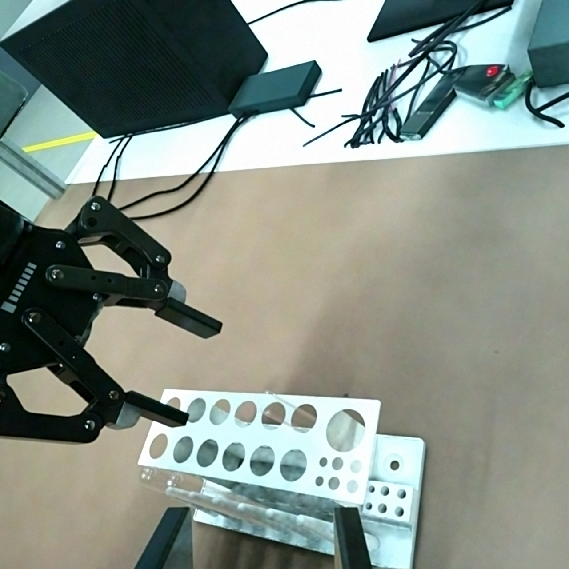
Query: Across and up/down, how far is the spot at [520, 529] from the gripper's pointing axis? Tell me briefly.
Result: Move 0.167 m right and 0.101 m down.
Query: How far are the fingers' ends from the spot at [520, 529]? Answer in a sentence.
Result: The distance from the fingertips to the spot at [520, 529] is 0.291 m.
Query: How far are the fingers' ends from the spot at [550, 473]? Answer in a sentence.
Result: The distance from the fingertips to the spot at [550, 473] is 0.302 m.
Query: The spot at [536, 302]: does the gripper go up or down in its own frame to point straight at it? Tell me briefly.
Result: You'd move up.
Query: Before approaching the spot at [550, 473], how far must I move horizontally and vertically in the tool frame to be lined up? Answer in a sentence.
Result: It's 0.192 m right and 0.065 m down in the gripper's frame.
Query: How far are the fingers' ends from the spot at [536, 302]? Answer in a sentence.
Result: The distance from the fingertips to the spot at [536, 302] is 0.372 m.
